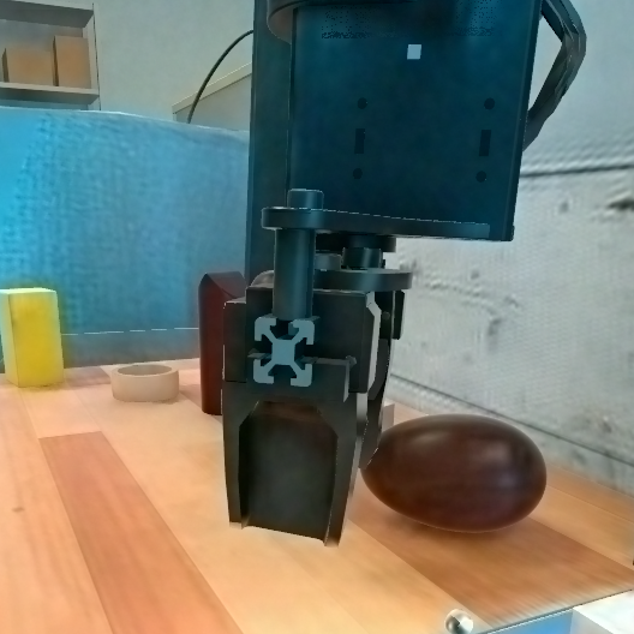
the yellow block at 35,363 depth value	16.9 inches
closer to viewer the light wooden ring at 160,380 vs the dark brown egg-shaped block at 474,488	the dark brown egg-shaped block
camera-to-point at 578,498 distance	10.2 inches
